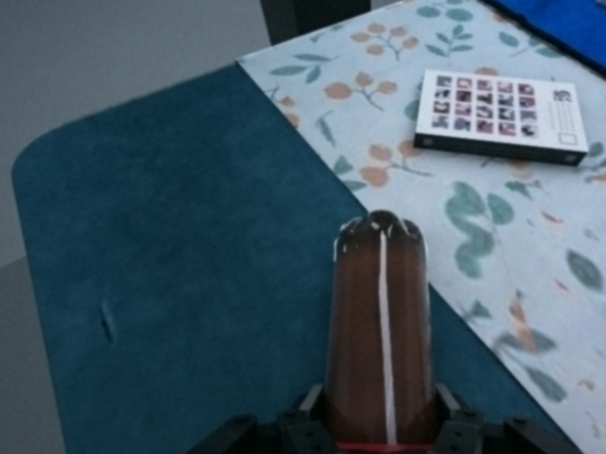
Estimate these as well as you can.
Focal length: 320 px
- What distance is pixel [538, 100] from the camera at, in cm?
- Roughly 27 centimetres.
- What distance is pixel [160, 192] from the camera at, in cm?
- Roughly 31 centimetres.
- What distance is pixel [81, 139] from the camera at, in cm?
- Roughly 36 centimetres.
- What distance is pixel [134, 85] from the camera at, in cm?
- Roughly 181 centimetres.
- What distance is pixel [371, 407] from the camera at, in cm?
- Roughly 12 centimetres.
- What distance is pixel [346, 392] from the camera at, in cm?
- Roughly 13 centimetres.
